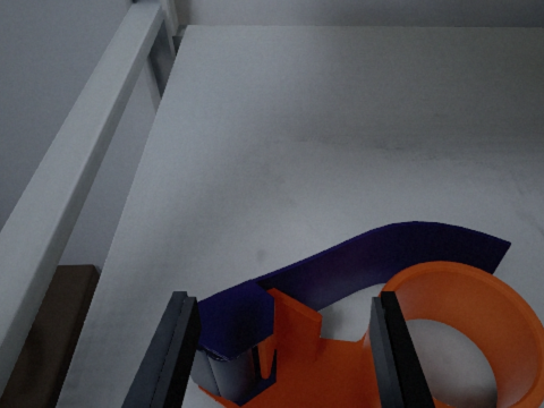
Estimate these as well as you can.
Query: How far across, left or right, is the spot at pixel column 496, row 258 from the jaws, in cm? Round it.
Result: 10 centimetres right
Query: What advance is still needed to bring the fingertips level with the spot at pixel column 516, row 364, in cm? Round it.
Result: 3 centimetres
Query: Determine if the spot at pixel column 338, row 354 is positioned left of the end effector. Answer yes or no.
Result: no
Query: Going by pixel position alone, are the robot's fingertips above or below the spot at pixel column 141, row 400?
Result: above
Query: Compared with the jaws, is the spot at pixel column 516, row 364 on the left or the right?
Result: right
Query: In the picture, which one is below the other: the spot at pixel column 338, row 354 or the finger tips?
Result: the spot at pixel column 338, row 354
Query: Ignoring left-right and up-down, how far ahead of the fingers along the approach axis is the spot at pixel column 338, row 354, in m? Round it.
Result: 0.05 metres
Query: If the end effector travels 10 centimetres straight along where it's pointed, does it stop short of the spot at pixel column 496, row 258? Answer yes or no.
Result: no
